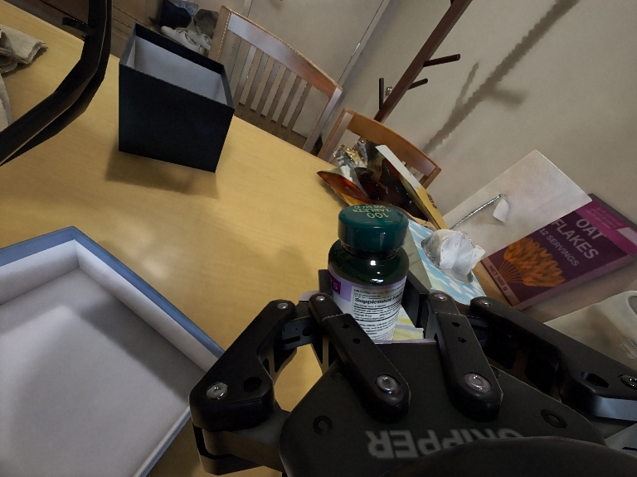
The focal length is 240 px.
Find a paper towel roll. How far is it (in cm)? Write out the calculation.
Location: (551, 199)
Endpoints: (494, 179), (533, 232)
Apparent size = sqrt((533 - 494)**2 + (232 - 179)**2) = 66 px
Real size ~ 13.8 cm
Distance from the camera = focal length * real size / apparent size = 240 * 13.8 / 66 = 50.2 cm
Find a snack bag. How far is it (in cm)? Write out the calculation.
Location: (403, 192)
Endpoints: (380, 200), (409, 171)
Apparent size = sqrt((409 - 380)**2 + (200 - 171)**2) = 41 px
Real size ~ 8.2 cm
Distance from the camera = focal length * real size / apparent size = 240 * 8.2 / 41 = 48.0 cm
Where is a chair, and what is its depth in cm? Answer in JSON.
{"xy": [323, 84], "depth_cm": 92.0}
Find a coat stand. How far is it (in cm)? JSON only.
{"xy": [444, 30], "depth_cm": 87.3}
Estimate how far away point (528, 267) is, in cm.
66.1
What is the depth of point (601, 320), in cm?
34.1
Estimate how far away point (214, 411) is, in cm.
6.5
